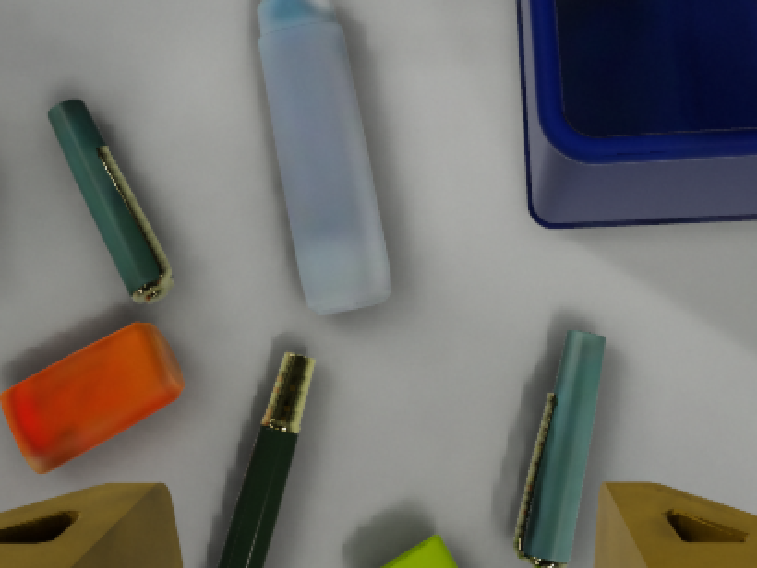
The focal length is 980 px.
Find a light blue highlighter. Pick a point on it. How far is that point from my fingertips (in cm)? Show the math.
Where the fingertips would meet: pixel (387, 530), depth ~ 9.2 cm
Light blue highlighter: pixel (303, 120), depth ~ 27.7 cm
Ahead = object depth - fingertip depth = 27.7 - 9.2 = 18.5 cm
Right of the fingertips ~ -4.0 cm
Down from the fingertips ~ -5.4 cm
Straight-line distance = sqrt(ahead**2 + right**2 + down**2) = sqrt(18.5**2 + (-4.0)**2 + (-5.4)**2) = 19.7 cm
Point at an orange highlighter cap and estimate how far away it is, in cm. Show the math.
Location: (80, 390)
Edge pixels: (71, 354), (115, 435)
Span in the image = sqrt((115 - 71)**2 + (435 - 354)**2) = 92 px
Real span ~ 2.5 cm
Depth = focal length * real span / span in the image = 980 * 2.5 / 92 = 26.6 cm
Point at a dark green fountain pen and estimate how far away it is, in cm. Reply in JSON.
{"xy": [285, 406], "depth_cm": 26.4}
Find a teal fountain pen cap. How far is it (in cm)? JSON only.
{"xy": [578, 408], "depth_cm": 26.3}
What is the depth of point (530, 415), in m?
0.27
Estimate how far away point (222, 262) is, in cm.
28.3
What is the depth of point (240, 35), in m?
0.30
